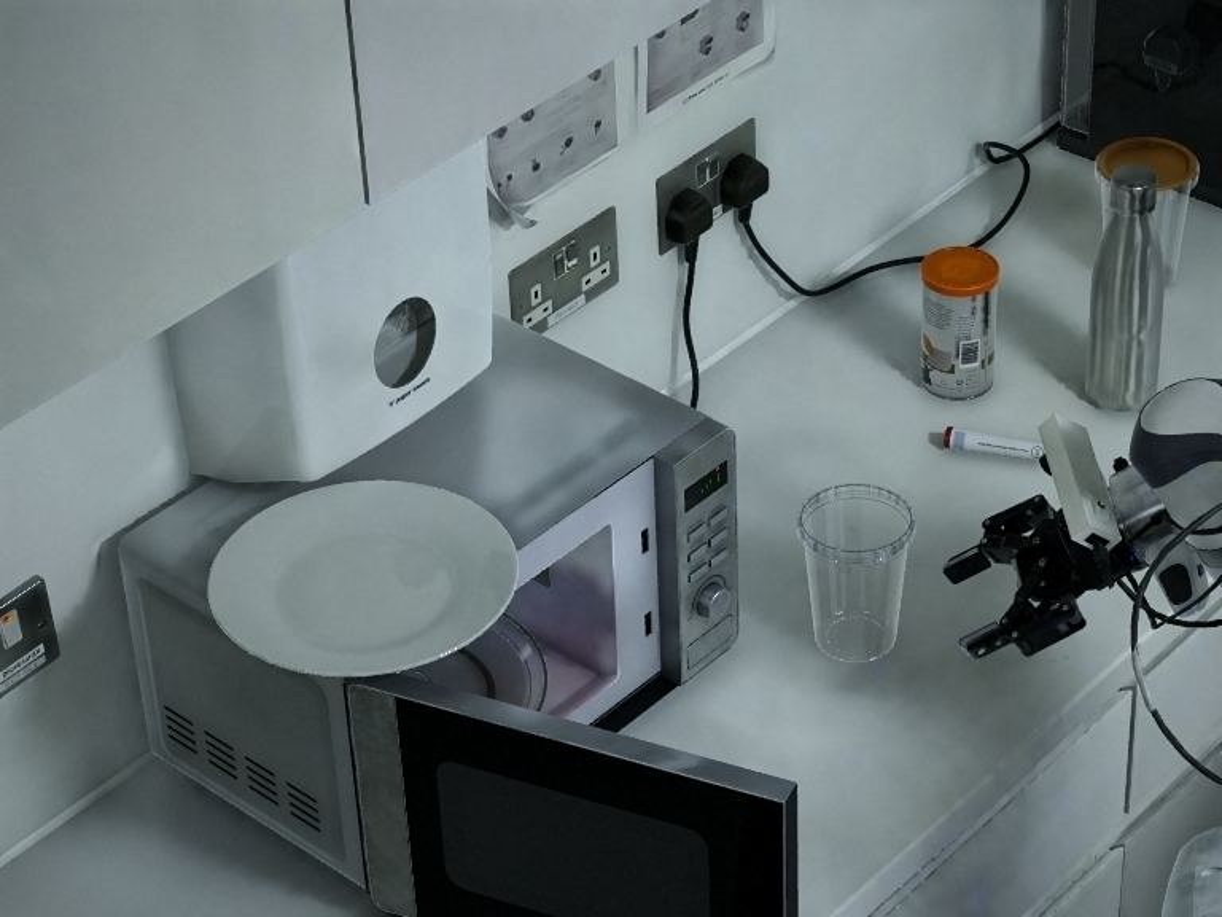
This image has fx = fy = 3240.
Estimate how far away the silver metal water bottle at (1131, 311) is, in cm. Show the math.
Real span ≈ 6.9 cm
Edge pixels: (1090, 309), (1163, 313)
Span in pixels = sqrt((1163 - 1090)^2 + (313 - 309)^2) = 73 px
Distance from the camera = focal length * real span / span in pixels = 3240 * 6.9 / 73 = 306.2 cm
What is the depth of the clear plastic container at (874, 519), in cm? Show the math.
Real span ≈ 15.6 cm
Edge pixels: (856, 483), (856, 661)
Span in pixels = 661 - 483 = 178 px
Distance from the camera = focal length * real span / span in pixels = 3240 * 15.6 / 178 = 284.0 cm
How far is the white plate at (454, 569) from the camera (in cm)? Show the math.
Real span ≈ 24.3 cm
Edge pixels: (208, 578), (518, 578)
Span in pixels = 518 - 208 = 310 px
Distance from the camera = focal length * real span / span in pixels = 3240 * 24.3 / 310 = 254.0 cm
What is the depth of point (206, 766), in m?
2.695
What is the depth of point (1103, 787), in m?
2.930
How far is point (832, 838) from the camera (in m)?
2.679
